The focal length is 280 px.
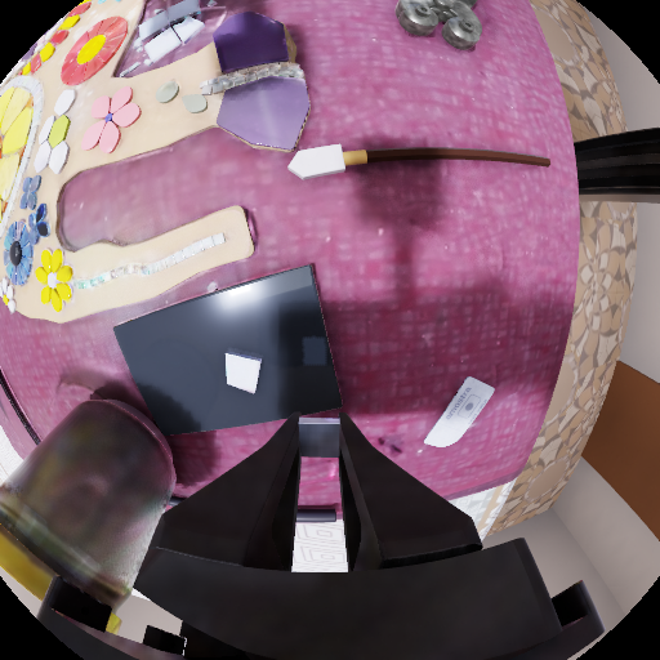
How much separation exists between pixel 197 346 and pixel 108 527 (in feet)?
0.357

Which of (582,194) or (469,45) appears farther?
(582,194)

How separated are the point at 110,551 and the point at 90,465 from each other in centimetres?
4.4

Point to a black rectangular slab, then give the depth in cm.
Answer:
(174,389), 14.6 cm

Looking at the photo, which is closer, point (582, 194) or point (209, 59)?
point (209, 59)

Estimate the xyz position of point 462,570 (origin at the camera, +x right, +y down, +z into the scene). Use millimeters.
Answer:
(22, 39, 31)

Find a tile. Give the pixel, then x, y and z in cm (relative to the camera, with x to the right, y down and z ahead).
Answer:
[321,444], at (-0.3, 4.5, 10.5)

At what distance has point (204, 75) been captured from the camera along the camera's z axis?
0.312 ft

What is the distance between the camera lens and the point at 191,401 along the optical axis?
149mm

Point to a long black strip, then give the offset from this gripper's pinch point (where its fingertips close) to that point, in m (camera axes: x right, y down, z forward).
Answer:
[36, 440], offset (-0.287, 0.070, 0.043)

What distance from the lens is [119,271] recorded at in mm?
122

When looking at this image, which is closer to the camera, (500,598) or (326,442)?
(500,598)

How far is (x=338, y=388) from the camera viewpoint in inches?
5.99

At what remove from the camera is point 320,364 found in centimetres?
14.6

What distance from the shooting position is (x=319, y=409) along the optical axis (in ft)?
0.509

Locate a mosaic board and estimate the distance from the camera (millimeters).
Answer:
(235, 93), 99 millimeters

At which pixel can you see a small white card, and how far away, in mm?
(463, 402), 167 mm

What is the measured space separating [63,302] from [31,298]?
0.042 m

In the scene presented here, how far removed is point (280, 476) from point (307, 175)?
0.389 feet

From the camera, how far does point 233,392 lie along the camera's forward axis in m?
0.148

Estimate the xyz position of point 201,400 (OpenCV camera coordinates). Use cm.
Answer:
(-7.4, 4.1, 14.9)

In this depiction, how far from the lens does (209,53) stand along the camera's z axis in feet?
0.296
